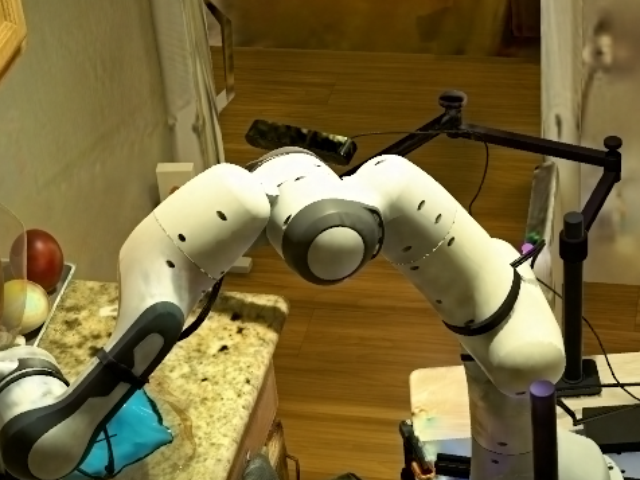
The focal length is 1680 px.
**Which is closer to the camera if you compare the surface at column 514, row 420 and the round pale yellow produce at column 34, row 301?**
surface at column 514, row 420

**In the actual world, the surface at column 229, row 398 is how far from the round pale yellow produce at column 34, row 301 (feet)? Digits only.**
1.2

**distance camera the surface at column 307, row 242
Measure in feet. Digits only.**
6.2

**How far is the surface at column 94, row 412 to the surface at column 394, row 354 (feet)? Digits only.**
7.1

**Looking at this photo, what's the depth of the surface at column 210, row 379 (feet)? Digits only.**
8.5

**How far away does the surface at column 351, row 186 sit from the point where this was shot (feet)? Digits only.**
6.5

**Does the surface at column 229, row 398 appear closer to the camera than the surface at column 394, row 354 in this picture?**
Yes.

